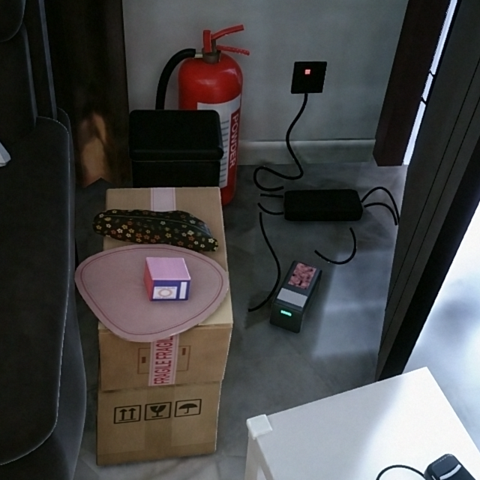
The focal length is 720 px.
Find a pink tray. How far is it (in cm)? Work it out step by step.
Position in the image: (108, 291)
Edges: (90, 309), (220, 266)
Apparent size = √((220 − 90)² + (309 − 266)²) = 137 px
Real size ≈ 24.0 cm
Depth = focal length × real size / apparent size = 720 × 24.0 / 137 = 126.1 cm
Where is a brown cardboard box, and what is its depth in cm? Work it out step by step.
Position in the image: (125, 414)
Edges: (96, 408), (218, 414)
Apparent size = √((218 − 96)² + (414 − 408)²) = 122 px
Real size ≈ 23.9 cm
Depth = focal length × real size / apparent size = 720 × 23.9 / 122 = 141.0 cm
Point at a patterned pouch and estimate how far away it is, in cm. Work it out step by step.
Position in the image: (136, 226)
Edges: (94, 217), (211, 234)
Apparent size = √((211 − 94)² + (234 − 217)²) = 118 px
Real size ≈ 21.5 cm
Depth = focal length × real size / apparent size = 720 × 21.5 / 118 = 131.2 cm
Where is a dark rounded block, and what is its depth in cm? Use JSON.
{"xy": [451, 469], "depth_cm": 113.8}
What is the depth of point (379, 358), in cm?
170.7
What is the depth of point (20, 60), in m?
1.25
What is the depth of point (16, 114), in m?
1.27
